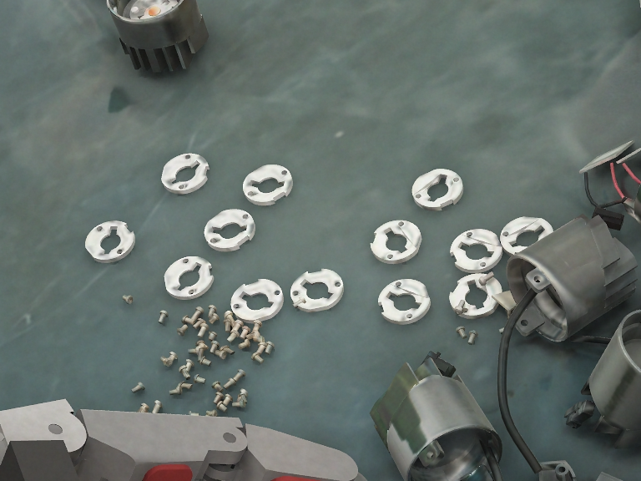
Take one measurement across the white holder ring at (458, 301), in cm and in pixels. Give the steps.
Actual size ≈ 2.5 cm
Edges: (449, 302), (502, 289)
Size in the image = √((502 - 449)² + (302 - 289)²) = 55 px
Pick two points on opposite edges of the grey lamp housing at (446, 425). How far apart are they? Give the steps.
Actual size ≈ 4.3 cm
Edges: (391, 456), (479, 407)
Size in the image = √((479 - 391)² + (456 - 407)²) = 101 px
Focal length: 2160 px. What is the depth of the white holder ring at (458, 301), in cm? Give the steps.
Distance = focal length · actual size / size in the image = 2160 · 2.5 / 55 = 98.2 cm
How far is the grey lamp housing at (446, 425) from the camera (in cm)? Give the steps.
Distance = focal length · actual size / size in the image = 2160 · 4.3 / 101 = 92.0 cm
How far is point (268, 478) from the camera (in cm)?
90.6
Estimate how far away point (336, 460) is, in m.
0.92
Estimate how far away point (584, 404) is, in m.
0.93
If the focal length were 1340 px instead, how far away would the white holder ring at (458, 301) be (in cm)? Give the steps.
Distance = focal length · actual size / size in the image = 1340 · 2.5 / 55 = 60.9 cm
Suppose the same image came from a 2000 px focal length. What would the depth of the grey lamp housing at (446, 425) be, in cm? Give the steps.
Distance = focal length · actual size / size in the image = 2000 · 4.3 / 101 = 85.1 cm
